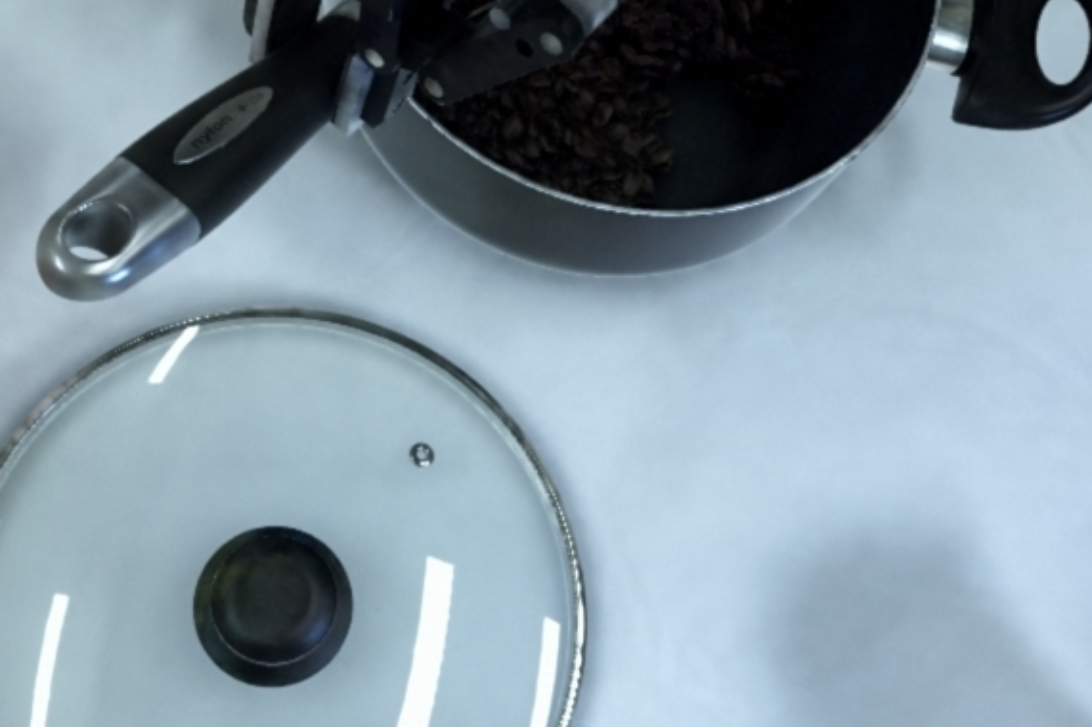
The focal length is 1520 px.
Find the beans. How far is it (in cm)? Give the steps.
Pixel: (637, 104)
Opposite edges: (572, 117), (669, 113)
Apparent size = √((669 - 572)² + (117 - 113)²) = 97 px
Real size ≈ 4.4 cm
Depth = focal length · real size / apparent size = 1520 · 4.4 / 97 = 68.9 cm
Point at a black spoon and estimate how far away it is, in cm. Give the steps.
Pixel: (205, 134)
Opposite edges: (177, 111), (246, 202)
Apparent size = √((246 - 177)² + (202 - 111)²) = 114 px
Real size ≈ 2.9 cm
Depth = focal length · real size / apparent size = 1520 · 2.9 / 114 = 38.7 cm
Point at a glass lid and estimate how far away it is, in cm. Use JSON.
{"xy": [157, 659], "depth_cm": 56.0}
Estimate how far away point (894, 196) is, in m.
0.683
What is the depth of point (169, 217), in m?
0.365
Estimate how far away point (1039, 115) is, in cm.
58.2
